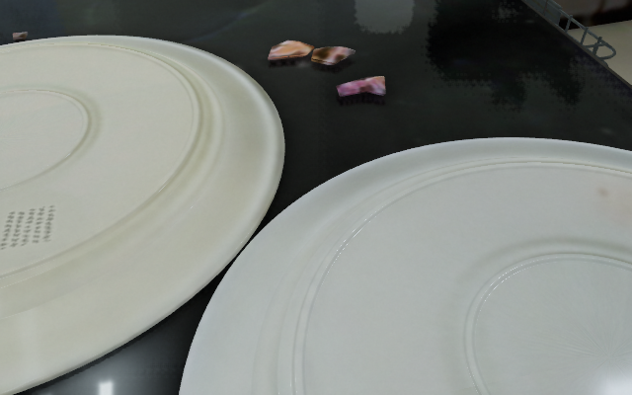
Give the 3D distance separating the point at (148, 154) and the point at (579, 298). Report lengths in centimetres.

It comes to 21.1 cm.

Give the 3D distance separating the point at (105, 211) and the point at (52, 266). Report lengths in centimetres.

It comes to 3.5 cm.

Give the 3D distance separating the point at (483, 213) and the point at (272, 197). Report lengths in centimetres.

It comes to 10.3 cm.

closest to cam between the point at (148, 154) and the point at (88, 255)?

The point at (88, 255) is nearer.

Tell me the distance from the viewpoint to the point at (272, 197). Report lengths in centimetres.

Maybe 29.8 cm.

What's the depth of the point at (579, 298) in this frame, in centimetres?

It's about 22.5 cm away.

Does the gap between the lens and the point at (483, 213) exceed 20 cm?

Yes

